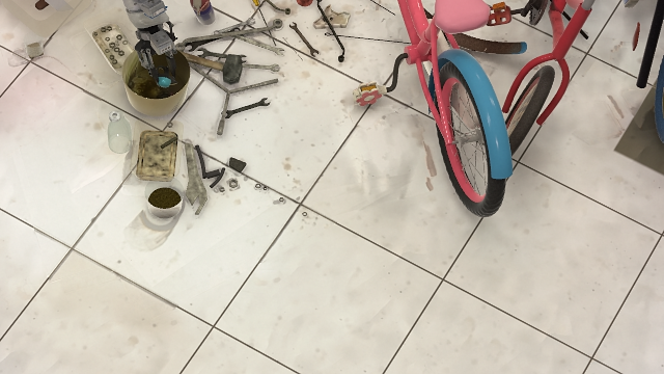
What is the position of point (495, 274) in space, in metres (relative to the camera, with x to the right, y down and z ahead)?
(0.380, 0.204, 4.346)

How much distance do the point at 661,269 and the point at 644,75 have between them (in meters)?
0.48

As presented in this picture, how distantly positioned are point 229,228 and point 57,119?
0.51 meters

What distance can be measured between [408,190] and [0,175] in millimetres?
966

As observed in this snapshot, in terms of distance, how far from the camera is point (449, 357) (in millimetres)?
4222

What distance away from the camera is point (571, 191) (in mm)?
4483

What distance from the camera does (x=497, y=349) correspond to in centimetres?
424.1

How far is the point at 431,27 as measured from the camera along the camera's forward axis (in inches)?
171.09

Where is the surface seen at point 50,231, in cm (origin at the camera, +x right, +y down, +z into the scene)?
(-65.3, 10.2, 433.4)

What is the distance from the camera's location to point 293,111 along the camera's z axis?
179.42 inches

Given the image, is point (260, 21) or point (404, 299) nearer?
point (404, 299)

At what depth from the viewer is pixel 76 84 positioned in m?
4.56

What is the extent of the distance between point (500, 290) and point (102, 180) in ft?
3.19

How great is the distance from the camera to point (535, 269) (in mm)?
4360

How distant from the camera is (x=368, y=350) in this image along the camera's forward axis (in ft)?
13.84

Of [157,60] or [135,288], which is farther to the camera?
[157,60]

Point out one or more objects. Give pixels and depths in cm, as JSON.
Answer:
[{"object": "grimy rectangular tray", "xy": [160, 159], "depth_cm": 445.6}, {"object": "wooden handled hammer", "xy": [230, 73], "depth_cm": 457.1}, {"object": "curved brown mudguard", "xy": [495, 49], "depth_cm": 466.8}]
